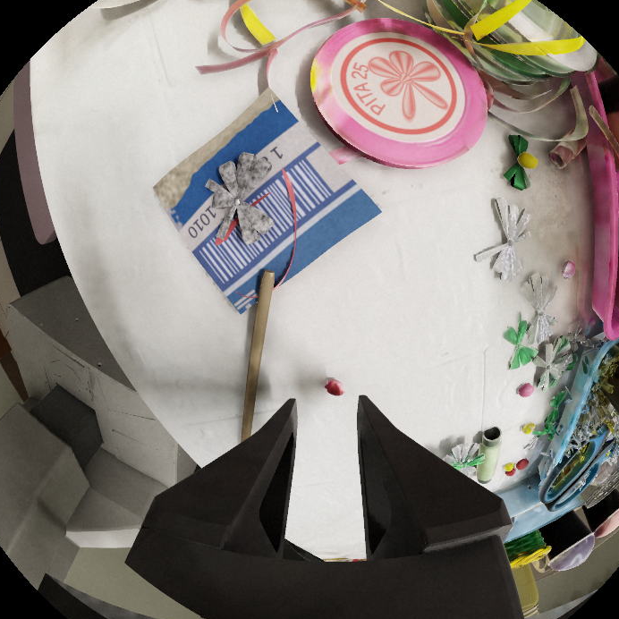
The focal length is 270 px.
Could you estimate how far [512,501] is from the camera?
0.15 metres

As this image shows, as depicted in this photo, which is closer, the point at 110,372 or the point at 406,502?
the point at 406,502

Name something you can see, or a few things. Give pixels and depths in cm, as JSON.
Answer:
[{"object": "green bow", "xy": [517, 167], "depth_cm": 7.8}, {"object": "silver bow", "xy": [250, 217], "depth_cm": 9.2}, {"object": "pink disc", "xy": [365, 78], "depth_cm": 7.0}]

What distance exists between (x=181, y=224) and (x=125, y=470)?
1.987 feet

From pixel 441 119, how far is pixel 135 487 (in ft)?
2.25

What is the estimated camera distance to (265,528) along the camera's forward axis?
0.07 m

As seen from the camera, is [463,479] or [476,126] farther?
[476,126]

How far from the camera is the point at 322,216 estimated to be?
0.09 m

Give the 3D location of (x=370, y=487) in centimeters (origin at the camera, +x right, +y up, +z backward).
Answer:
(2.1, -6.3, -7.9)

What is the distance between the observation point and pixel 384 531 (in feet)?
0.22

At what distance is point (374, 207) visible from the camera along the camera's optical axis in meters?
0.09

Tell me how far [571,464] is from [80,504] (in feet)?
2.54

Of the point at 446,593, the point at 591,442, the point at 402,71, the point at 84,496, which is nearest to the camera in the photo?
the point at 446,593

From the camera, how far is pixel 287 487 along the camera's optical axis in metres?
0.08

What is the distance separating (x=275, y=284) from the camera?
0.11 m

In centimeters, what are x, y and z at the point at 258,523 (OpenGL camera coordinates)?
(-1.3, -5.1, -4.9)

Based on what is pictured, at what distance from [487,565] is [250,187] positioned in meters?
0.12

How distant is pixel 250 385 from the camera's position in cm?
12.4
